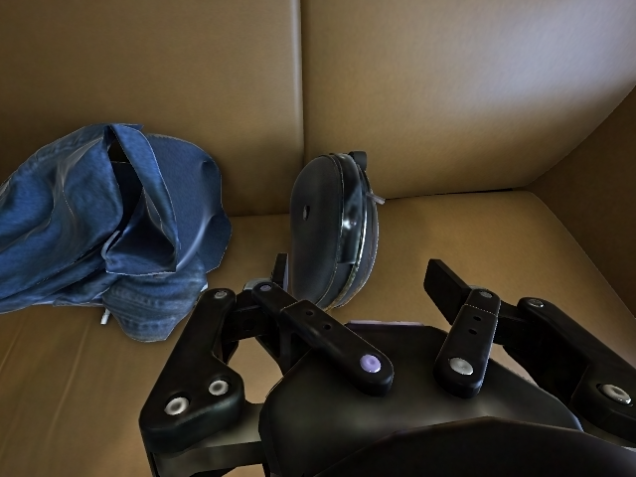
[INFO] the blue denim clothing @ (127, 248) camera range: 29.8 centimetres
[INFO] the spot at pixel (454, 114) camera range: 39.7 centimetres
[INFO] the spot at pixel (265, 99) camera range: 35.8 centimetres
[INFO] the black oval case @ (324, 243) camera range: 31.7 centimetres
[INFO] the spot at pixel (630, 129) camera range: 45.1 centimetres
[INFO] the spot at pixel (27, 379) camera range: 35.5 centimetres
